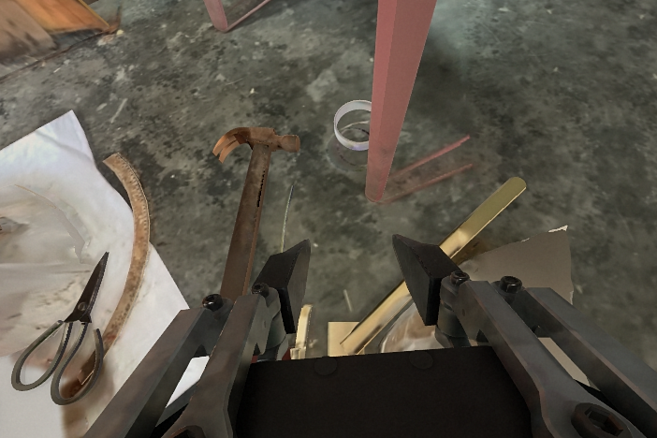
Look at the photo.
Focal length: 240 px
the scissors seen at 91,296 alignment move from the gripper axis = left: 35.2 centimetres / down: 14.4 centimetres
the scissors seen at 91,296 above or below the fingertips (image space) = below
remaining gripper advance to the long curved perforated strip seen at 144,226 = 22.1 centimetres
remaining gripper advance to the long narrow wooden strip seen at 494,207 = 19.1 centimetres
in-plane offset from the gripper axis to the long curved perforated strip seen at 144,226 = left: 30.1 centimetres / down: 6.5 centimetres
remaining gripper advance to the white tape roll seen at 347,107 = 33.0 centimetres
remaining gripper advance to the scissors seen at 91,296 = 15.3 centimetres
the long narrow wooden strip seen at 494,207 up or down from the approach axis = down
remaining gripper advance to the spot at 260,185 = 23.5 centimetres
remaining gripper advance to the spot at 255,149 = 27.2 centimetres
